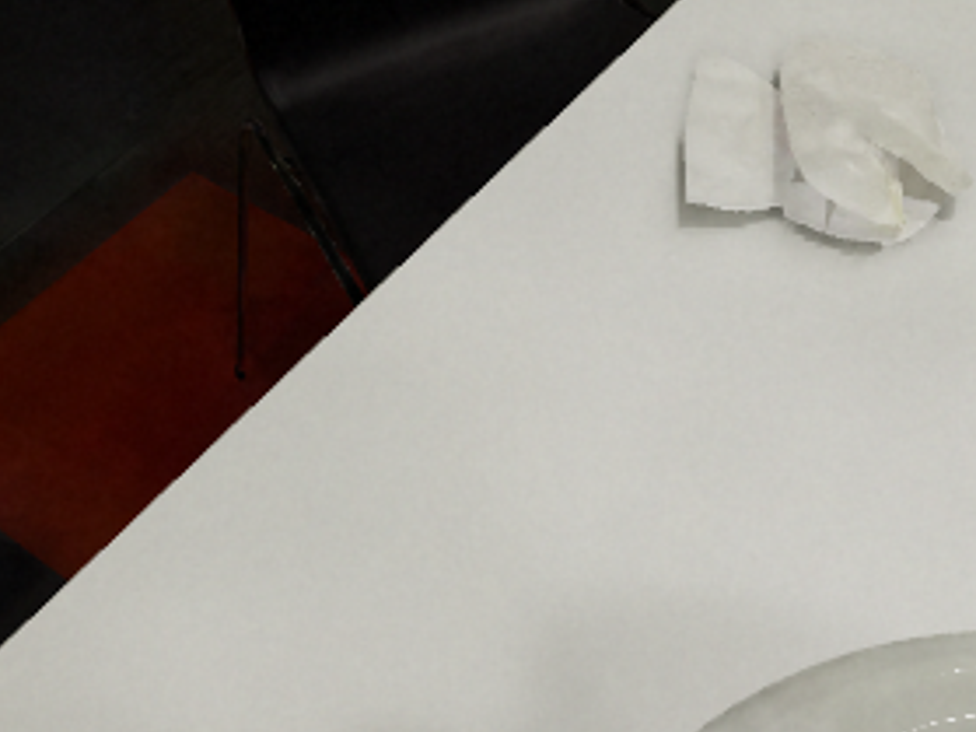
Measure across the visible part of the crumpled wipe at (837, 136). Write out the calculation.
Actual size ≈ 14.1 cm
Opposite edges: (689, 102), (965, 166)
Size in the image = √((965 - 689)² + (166 - 102)²) = 283 px
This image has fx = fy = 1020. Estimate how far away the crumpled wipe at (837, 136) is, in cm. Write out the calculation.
Distance from the camera = focal length · actual size / size in the image = 1020 · 14.1 / 283 = 50.8 cm
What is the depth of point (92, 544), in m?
1.245
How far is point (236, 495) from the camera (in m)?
0.425
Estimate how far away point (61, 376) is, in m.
1.384
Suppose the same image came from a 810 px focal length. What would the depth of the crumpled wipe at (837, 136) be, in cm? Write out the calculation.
Distance from the camera = focal length · actual size / size in the image = 810 · 14.1 / 283 = 40.4 cm
